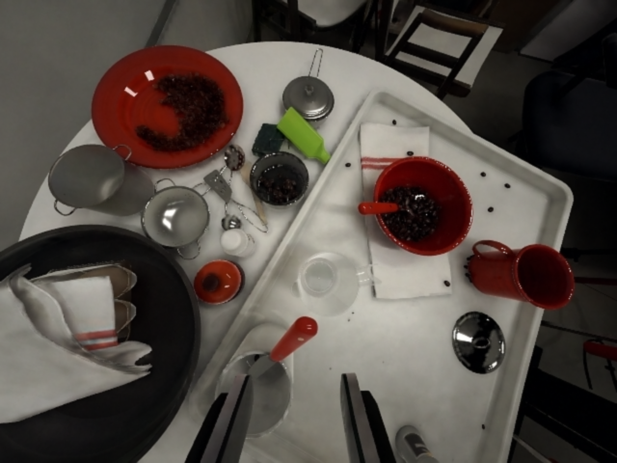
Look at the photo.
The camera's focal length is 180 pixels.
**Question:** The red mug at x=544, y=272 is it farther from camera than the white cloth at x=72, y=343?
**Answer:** Yes

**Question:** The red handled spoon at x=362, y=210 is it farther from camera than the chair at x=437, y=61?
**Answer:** No

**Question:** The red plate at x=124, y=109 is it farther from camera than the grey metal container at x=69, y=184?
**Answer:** Yes

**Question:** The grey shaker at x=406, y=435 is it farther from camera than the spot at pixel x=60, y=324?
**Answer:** Yes

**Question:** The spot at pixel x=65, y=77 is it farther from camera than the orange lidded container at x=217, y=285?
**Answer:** Yes

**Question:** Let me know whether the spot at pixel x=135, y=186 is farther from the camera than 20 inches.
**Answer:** No

